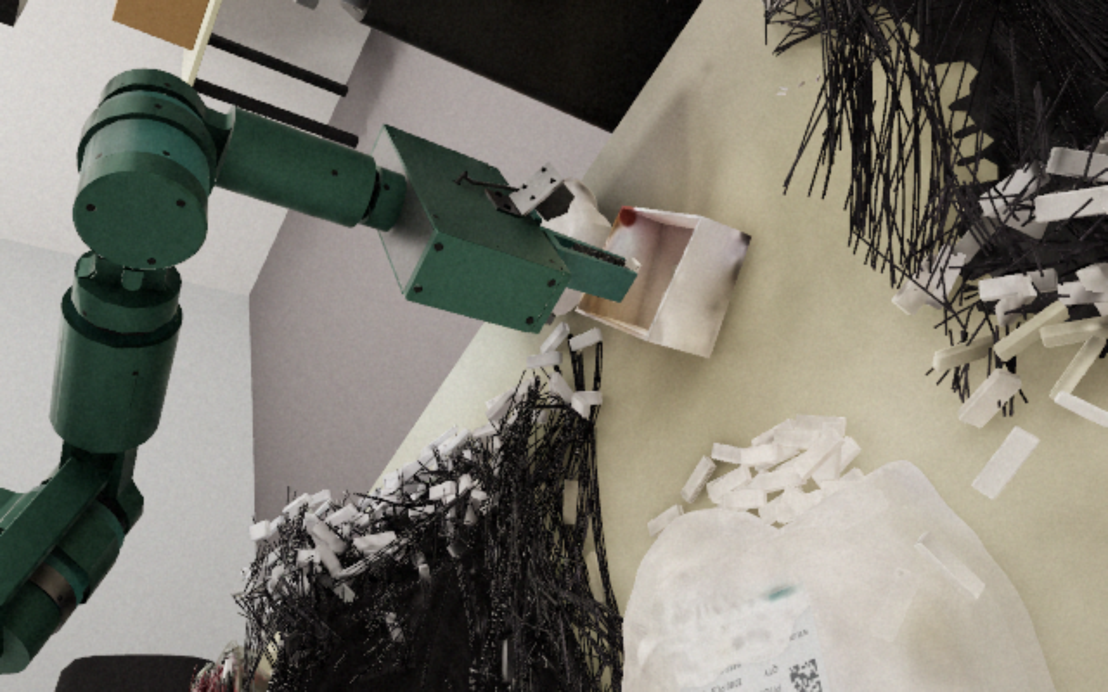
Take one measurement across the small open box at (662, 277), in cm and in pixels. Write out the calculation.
Actual size: about 9.1 cm
Edge pixels: (641, 339), (684, 214)
Size in the image = sqrt((684 - 641)^2 + (339 - 214)^2) = 132 px
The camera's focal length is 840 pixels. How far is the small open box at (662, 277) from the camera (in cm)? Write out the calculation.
Depth = focal length * actual size / size in the image = 840 * 9.1 / 132 = 57.9 cm
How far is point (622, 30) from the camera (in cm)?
72.6
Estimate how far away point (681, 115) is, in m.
0.665
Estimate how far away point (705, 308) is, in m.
0.568
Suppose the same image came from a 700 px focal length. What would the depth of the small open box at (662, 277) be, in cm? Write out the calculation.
Depth = focal length * actual size / size in the image = 700 * 9.1 / 132 = 48.3 cm
